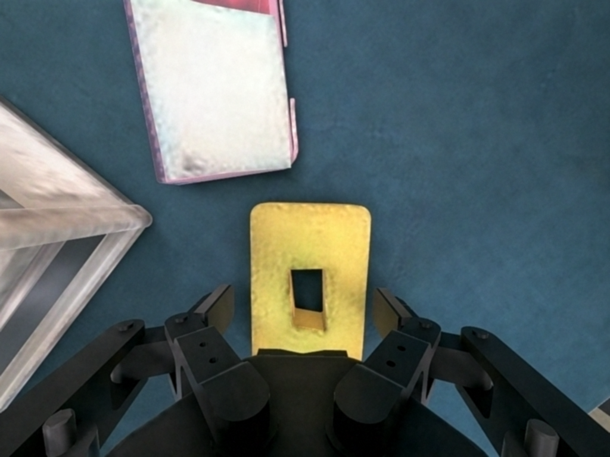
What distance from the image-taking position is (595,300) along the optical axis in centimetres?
16.5

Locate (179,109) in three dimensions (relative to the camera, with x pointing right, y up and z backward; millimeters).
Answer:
(-69, 65, -125)

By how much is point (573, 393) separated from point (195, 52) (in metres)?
0.349

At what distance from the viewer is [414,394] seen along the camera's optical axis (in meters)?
0.075

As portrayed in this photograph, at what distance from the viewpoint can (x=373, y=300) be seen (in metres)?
0.138

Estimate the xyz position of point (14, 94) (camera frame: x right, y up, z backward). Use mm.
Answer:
(-185, 86, -146)

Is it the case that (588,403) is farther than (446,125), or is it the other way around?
(588,403)

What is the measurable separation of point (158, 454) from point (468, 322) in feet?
0.637

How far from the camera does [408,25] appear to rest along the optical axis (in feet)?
0.461

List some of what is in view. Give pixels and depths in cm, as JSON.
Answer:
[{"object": "yellow sponge block", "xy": [274, 255], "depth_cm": 13.5}, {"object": "flat case", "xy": [217, 129], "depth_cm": 12.7}]

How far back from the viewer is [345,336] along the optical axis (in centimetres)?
14.2

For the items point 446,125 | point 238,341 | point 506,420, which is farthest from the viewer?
point 238,341

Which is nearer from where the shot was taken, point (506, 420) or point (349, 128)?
point (506, 420)

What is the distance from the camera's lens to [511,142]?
5.91 inches

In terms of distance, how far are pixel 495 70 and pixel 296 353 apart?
0.655 feet

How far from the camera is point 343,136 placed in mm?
149

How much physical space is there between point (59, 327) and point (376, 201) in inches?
9.25

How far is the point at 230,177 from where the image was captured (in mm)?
153
